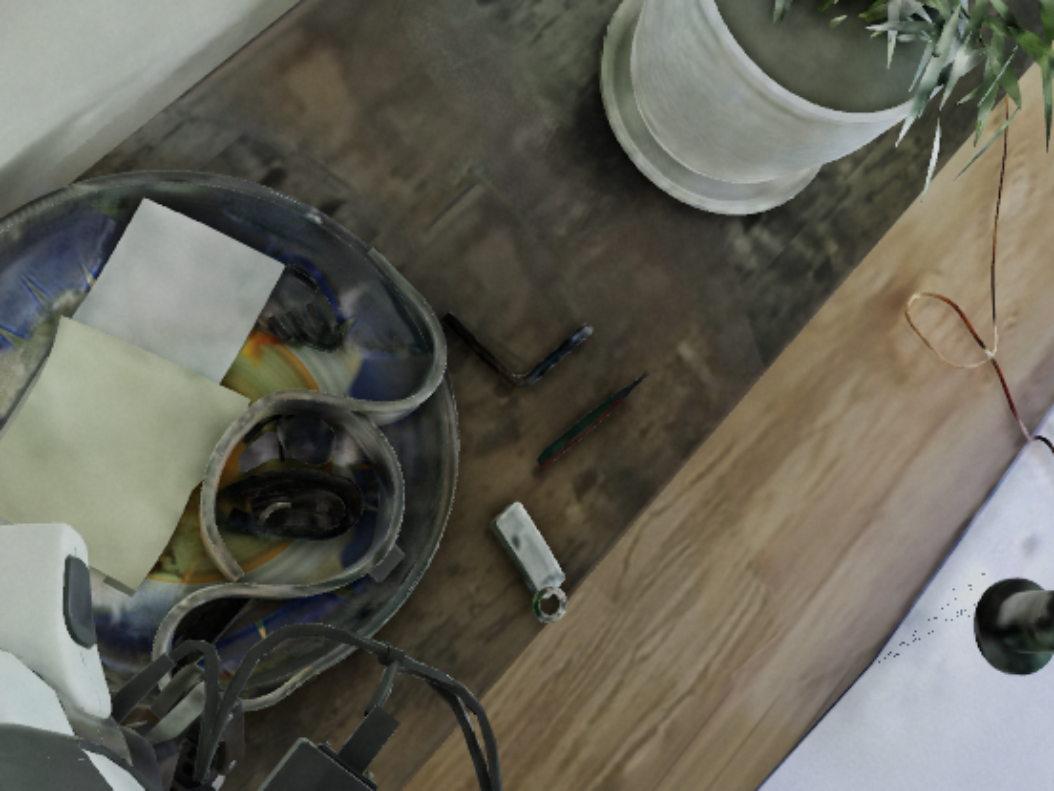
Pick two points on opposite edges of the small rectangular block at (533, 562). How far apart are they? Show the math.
Actual size ≈ 7.0 cm
Edge pixels: (505, 508), (561, 617)
Size in the image = √((561 − 505)² + (617 − 508)²) = 123 px
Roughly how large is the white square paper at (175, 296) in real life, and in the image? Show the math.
Actual size ≈ 7.4 cm
Edge pixels: (149, 351), (210, 227)
Size in the image = √((210 − 149)² + (351 − 227)²) = 138 px
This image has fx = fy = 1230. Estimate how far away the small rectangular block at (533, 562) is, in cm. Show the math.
Distance = focal length × actual size ÷ size in the image = 1230 × 7.0 ÷ 123 = 70.0 cm
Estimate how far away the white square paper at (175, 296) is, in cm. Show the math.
Distance = focal length × actual size ÷ size in the image = 1230 × 7.4 ÷ 138 = 66.0 cm
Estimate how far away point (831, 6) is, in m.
0.67
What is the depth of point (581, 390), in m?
0.76
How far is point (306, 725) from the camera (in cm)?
67.0
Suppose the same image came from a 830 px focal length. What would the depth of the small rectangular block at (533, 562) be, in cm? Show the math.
Distance = focal length × actual size ÷ size in the image = 830 × 7.0 ÷ 123 = 47.2 cm
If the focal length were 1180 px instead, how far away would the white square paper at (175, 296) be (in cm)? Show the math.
Distance = focal length × actual size ÷ size in the image = 1180 × 7.4 ÷ 138 = 63.3 cm
